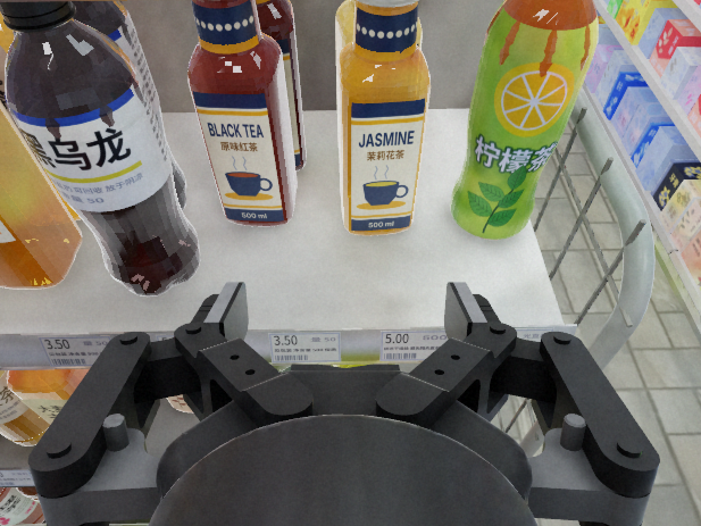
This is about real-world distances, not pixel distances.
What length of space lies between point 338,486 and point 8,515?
2.636ft

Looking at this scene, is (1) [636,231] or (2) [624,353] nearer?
(1) [636,231]

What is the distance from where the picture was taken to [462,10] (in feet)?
1.455

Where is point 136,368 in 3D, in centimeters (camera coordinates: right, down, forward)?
(-6.1, 3.0, 14.3)

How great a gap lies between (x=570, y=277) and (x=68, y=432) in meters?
2.061

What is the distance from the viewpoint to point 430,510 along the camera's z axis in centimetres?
6.7

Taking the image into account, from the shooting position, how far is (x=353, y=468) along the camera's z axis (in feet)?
0.235

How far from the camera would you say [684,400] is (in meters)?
1.649

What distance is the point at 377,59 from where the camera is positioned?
0.976 ft

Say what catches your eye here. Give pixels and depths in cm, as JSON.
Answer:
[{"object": "dark oolong bottle", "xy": [81, 74], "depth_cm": 24.5}, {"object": "drink bottle", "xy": [543, 77], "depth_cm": 29.0}, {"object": "red tea bottle", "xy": [263, 141], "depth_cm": 34.3}, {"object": "golden bottle", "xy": [387, 119], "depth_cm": 31.8}]

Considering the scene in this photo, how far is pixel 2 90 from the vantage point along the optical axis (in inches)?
12.71

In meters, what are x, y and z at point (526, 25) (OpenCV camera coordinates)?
(0.096, -0.130, 0.279)

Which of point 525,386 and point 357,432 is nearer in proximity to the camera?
point 357,432

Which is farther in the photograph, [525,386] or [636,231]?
[636,231]

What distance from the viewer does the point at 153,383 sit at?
0.513 feet

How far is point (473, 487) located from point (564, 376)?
0.074 m

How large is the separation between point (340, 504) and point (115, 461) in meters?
0.076

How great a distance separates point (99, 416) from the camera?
4.78 inches
